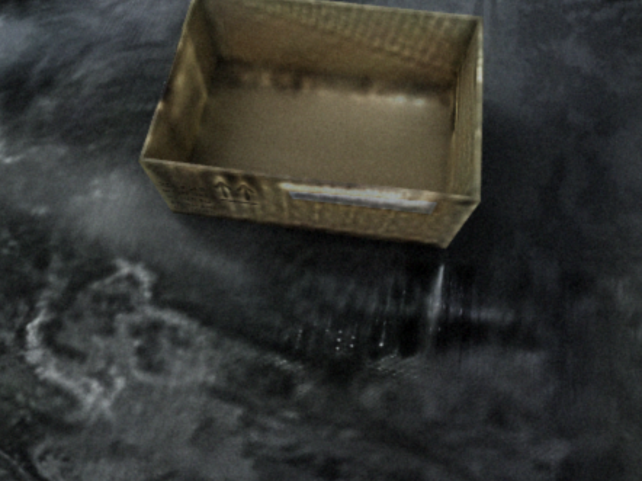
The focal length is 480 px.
Measured across, the brown box at pixel (304, 124) comes to 9.2 in.
In camera coordinates, the brown box at pixel (304, 124) has a depth of 16.9 in.
